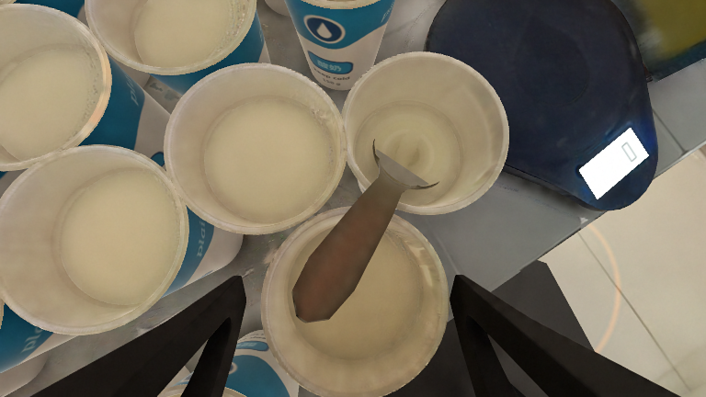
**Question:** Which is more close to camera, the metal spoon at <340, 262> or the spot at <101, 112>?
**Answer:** the metal spoon at <340, 262>

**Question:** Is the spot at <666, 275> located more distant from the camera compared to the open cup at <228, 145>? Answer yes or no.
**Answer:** yes

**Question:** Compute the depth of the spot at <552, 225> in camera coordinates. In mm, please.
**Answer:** 204 mm

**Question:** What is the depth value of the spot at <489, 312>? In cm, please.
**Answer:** 8.4 cm

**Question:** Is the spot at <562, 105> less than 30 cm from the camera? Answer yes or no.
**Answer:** yes

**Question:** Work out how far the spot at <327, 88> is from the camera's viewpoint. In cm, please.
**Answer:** 21.2 cm

